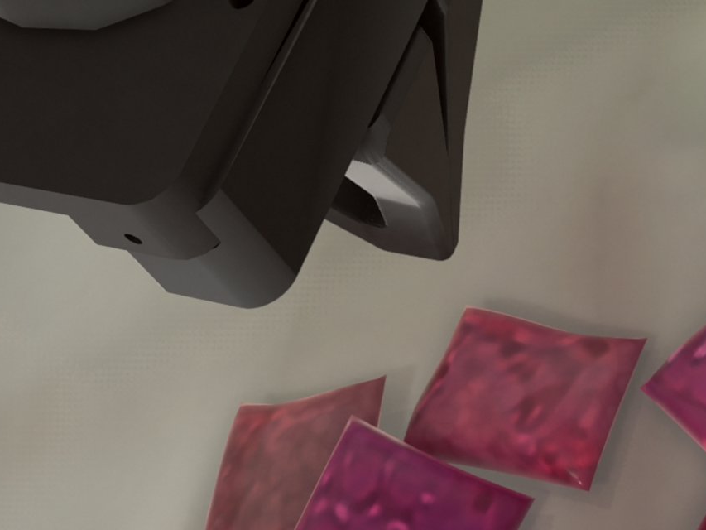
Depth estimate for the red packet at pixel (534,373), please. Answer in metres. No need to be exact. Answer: The red packet at pixel (534,373) sits 0.38 m from the camera.
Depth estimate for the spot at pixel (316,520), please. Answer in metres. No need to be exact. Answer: The spot at pixel (316,520) sits 0.38 m from the camera.
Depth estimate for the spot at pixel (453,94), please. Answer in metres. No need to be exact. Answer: The spot at pixel (453,94) sits 0.29 m from the camera.
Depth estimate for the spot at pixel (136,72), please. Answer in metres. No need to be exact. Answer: The spot at pixel (136,72) sits 0.24 m from the camera.
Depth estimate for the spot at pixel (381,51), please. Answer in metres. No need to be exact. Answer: The spot at pixel (381,51) sits 0.26 m from the camera.
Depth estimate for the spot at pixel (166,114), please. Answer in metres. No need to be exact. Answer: The spot at pixel (166,114) sits 0.24 m from the camera.
